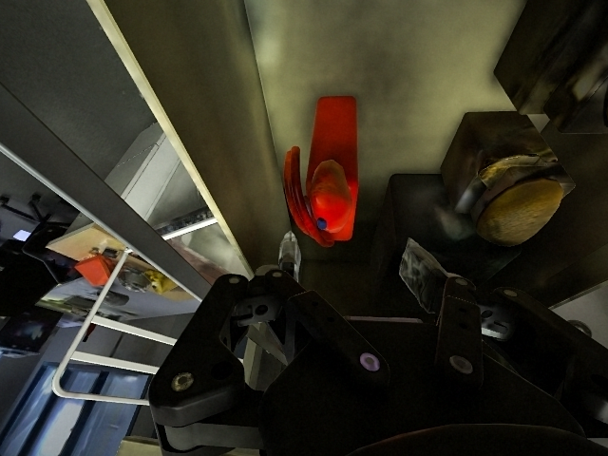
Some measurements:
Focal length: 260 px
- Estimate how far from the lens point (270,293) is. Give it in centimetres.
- 10.7 centimetres
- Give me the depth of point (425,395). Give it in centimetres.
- 7.0 centimetres
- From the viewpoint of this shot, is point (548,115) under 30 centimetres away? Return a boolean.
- true
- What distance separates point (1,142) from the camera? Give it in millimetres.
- 57 millimetres
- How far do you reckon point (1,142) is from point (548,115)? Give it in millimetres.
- 295 millimetres
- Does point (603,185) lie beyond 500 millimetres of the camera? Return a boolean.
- false
